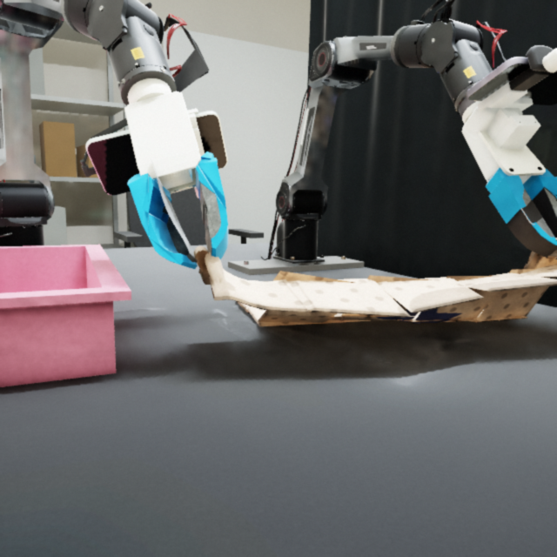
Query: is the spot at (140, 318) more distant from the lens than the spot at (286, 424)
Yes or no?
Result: yes
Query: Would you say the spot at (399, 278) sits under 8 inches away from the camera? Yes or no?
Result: no
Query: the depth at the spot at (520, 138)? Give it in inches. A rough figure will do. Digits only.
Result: 23
